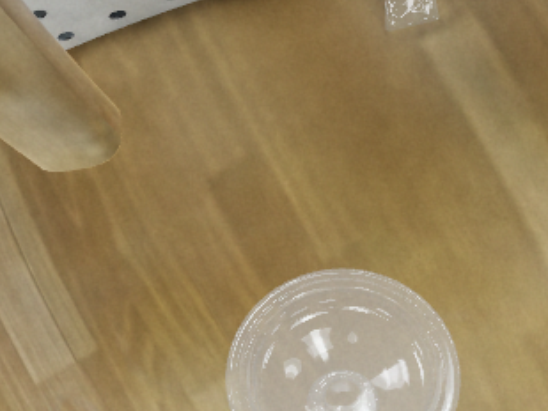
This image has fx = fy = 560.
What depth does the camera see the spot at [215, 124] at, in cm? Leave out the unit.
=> 23.1
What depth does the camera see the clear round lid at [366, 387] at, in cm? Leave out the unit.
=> 18.7
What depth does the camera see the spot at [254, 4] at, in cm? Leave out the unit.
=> 23.1
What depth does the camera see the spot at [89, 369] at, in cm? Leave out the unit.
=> 23.6
